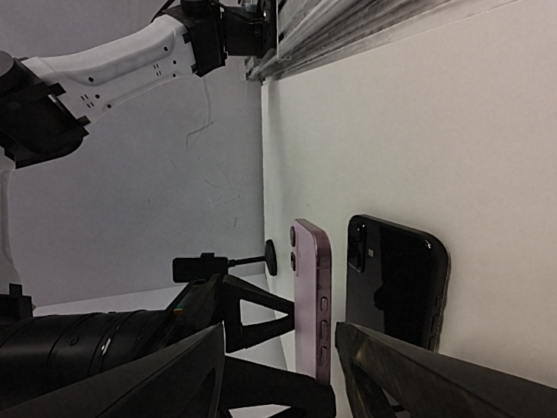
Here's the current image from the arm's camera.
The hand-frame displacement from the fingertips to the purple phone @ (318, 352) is 0.021 m to the right, 0.021 m down and 0.020 m forward.
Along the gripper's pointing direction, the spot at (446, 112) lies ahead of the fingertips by 0.016 m.
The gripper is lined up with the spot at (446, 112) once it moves 0.074 m to the right and 0.092 m up.
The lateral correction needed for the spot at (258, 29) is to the left.
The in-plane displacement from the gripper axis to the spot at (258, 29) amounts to 0.018 m to the left and 0.321 m up.
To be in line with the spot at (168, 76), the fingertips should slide 0.156 m to the left.
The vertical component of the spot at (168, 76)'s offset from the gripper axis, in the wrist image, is 0.253 m up.
